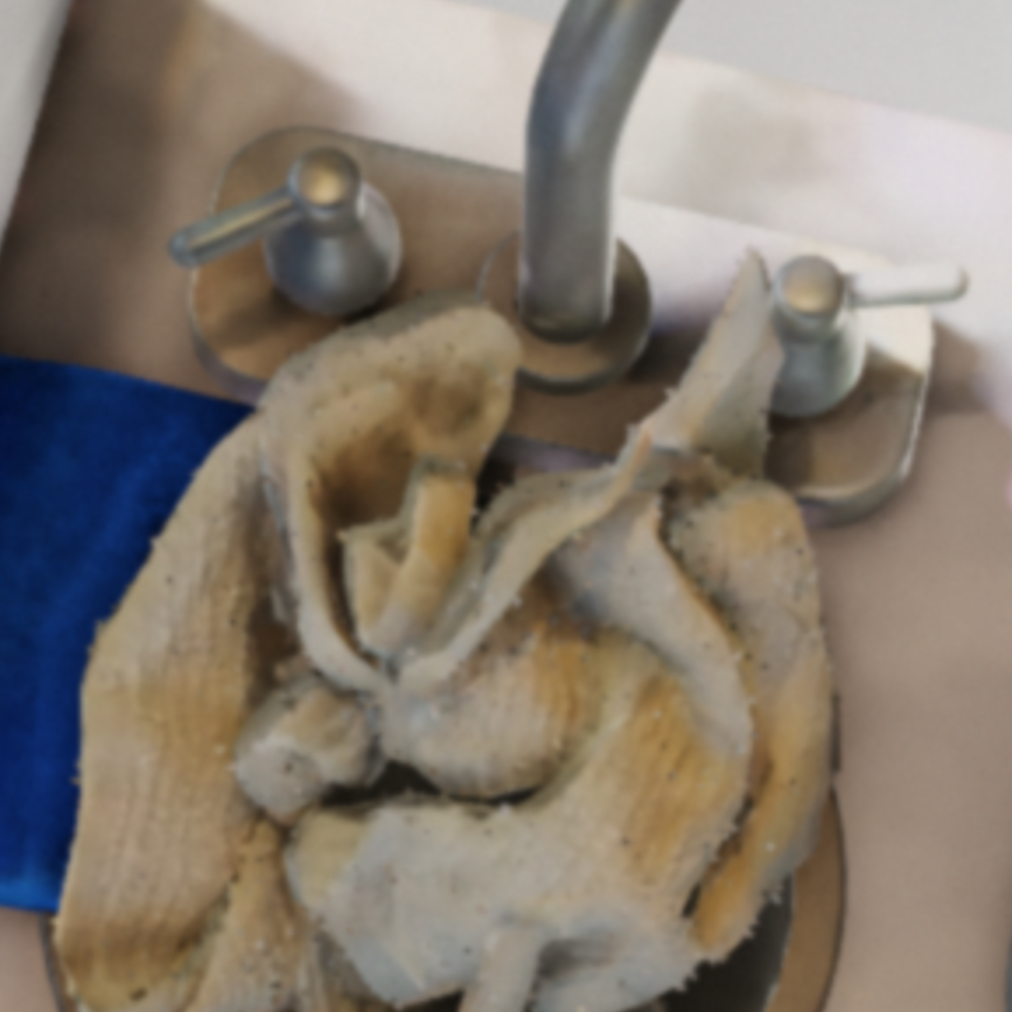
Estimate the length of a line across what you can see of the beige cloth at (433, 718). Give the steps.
True size ≈ 15.3 cm
Endpoints: (81, 767), (829, 665)
Size in the image = √((829 − 81)² + (767 − 665)²) = 755 px
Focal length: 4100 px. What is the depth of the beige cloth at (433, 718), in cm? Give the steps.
Distance from the camera = focal length × true size ÷ size in the image = 4100 × 15.3 ÷ 755 = 83.1 cm
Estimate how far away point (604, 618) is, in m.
0.832
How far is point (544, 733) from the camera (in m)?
0.820
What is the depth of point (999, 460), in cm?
89.2
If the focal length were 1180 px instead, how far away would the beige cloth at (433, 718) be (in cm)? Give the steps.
Distance from the camera = focal length × true size ÷ size in the image = 1180 × 15.3 ÷ 755 = 23.9 cm
